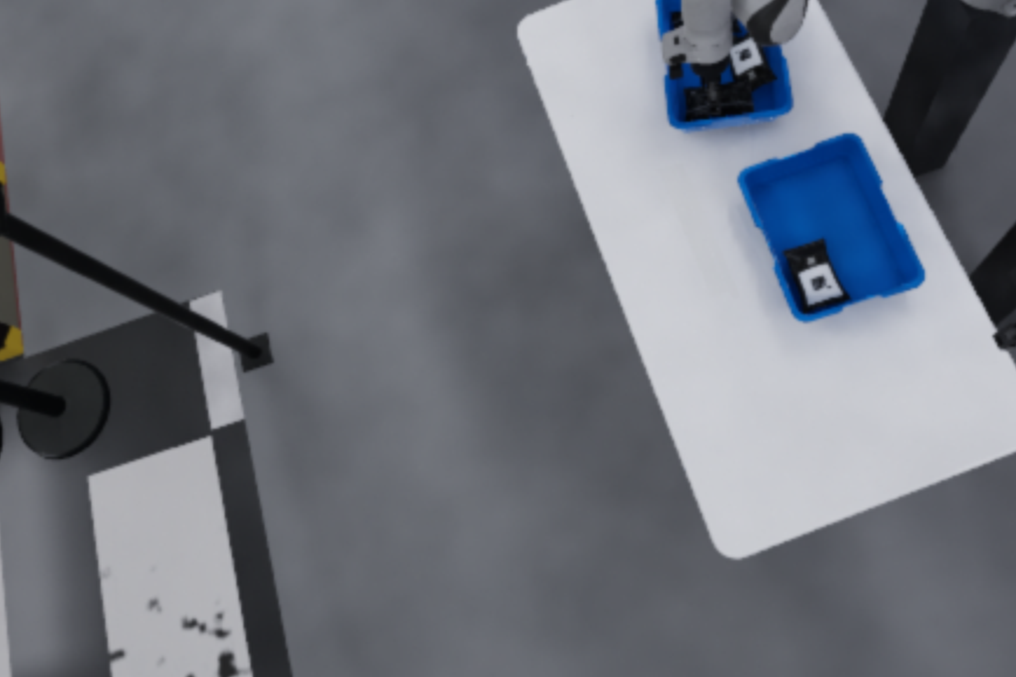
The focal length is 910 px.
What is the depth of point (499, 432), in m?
2.607
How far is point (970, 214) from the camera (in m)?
2.522
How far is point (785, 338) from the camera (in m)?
1.722
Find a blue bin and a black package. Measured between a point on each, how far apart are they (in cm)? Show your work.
Blue bin: pixel (867, 228), depth ~ 174.2 cm
Black package: pixel (813, 291), depth ~ 170.0 cm
Offset across the image ~ 16.9 cm
Depth offset = 174.2 - 170.0 = 4.2 cm
Distance = sqrt(offset across the image**2 + depth offset**2) = sqrt(16.9**2 + 4.2**2) = 17.4 cm
